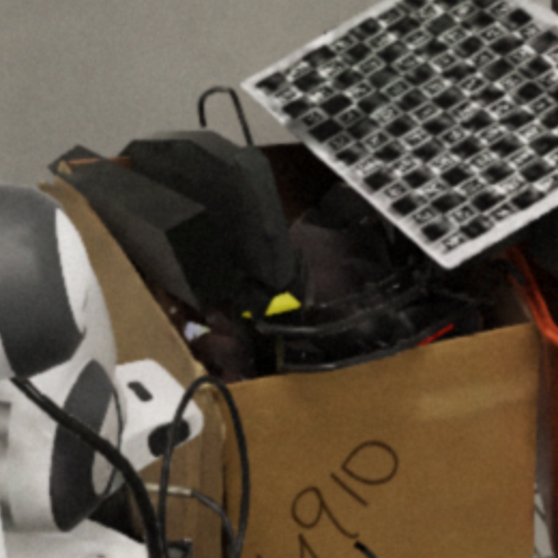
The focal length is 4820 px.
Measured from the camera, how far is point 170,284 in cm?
329.4

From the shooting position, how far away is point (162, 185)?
334.5 centimetres

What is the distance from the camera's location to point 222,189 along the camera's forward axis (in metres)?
3.302

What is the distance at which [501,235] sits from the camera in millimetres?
3179

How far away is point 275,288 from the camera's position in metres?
3.259

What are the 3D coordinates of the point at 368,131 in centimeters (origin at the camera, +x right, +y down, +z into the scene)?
(6.1, -10.1, 330.9)

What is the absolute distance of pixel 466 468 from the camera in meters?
3.282

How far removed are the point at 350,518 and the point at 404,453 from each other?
2.29 inches

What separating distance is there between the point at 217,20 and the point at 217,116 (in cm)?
9.7

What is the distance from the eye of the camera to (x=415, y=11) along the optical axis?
11.162 feet

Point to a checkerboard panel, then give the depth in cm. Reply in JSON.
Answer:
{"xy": [445, 121], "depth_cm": 329.3}

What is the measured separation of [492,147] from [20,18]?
0.985m

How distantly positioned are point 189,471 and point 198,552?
0.197 feet

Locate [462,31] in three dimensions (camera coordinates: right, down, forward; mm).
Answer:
(128, -173, 3368)

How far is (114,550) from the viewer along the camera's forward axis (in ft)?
9.888
